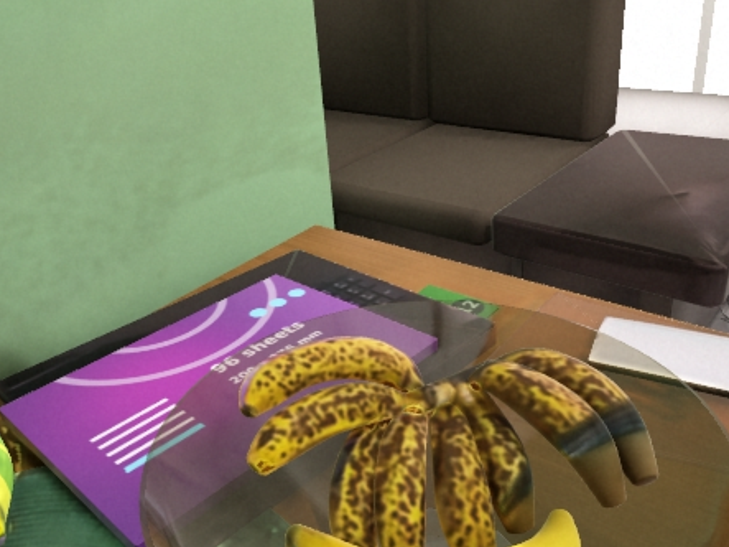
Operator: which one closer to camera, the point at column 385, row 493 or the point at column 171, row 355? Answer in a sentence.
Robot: Between the point at column 385, row 493 and the point at column 171, row 355, the one closer to the camera is the point at column 385, row 493.
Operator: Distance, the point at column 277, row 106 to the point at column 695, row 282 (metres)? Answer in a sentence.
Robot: The real-world distance between the point at column 277, row 106 and the point at column 695, row 282 is approximately 1.05 m.
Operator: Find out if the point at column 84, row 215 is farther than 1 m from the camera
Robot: No.
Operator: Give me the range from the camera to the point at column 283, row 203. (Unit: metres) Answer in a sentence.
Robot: In this image, the depth of the point at column 283, row 203 is roughly 0.87 m.
